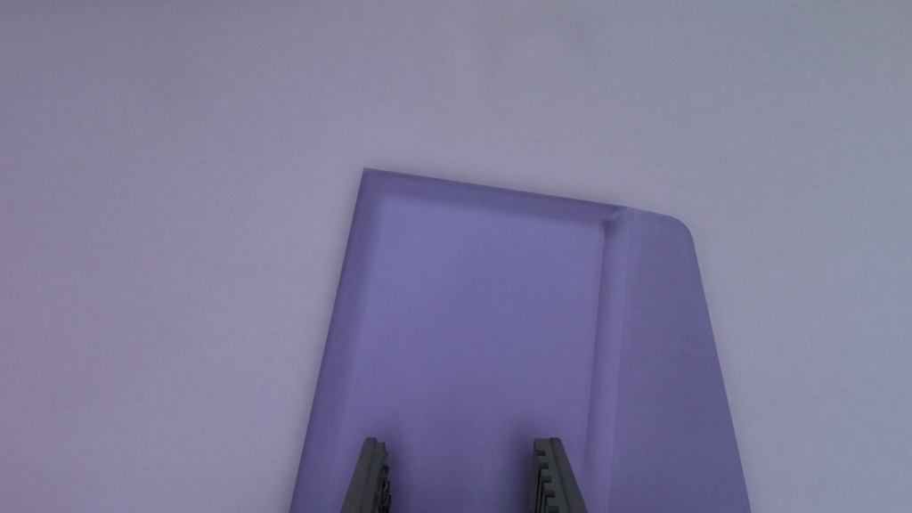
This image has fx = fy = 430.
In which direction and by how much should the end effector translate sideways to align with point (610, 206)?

In the left-right direction, point (610, 206) is displaced from the claw by 60 millimeters right.

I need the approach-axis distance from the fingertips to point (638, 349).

The fingertips would come level with point (638, 349) after a forward move of 47 millimeters.

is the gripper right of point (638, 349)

no

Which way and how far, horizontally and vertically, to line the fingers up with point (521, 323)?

Aiming the tool tip at point (521, 323) without moving forward requires 22 millimeters right and 21 millimeters up.

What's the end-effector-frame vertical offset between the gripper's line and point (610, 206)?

In gripper coordinates, the vertical delta from the gripper's pointing axis to point (610, 206) is 55 millimeters up.

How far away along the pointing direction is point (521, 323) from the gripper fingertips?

In the gripper's forward direction, the gap from the tips to point (521, 323) measures 44 millimeters.

